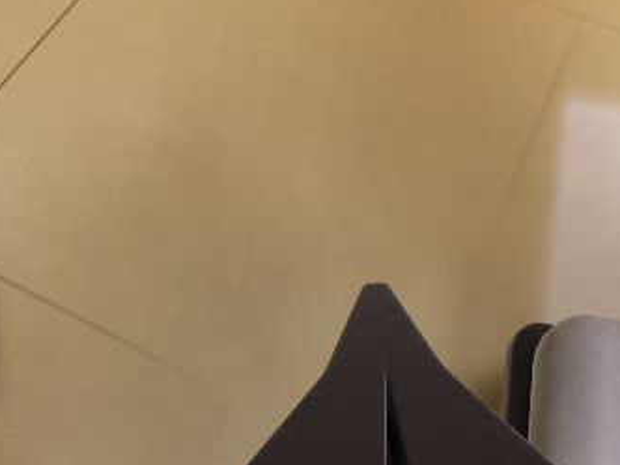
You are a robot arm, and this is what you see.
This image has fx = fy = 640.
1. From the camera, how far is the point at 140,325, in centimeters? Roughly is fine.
It's 67 cm away.
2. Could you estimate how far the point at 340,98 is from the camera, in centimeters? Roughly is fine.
Estimated at 75 cm.
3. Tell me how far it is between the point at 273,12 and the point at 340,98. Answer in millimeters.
158 mm or so.
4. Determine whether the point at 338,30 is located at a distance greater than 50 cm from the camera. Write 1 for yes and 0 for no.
1
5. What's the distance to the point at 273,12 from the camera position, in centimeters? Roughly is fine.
Estimated at 81 cm.
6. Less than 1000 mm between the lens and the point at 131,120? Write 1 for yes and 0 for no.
1
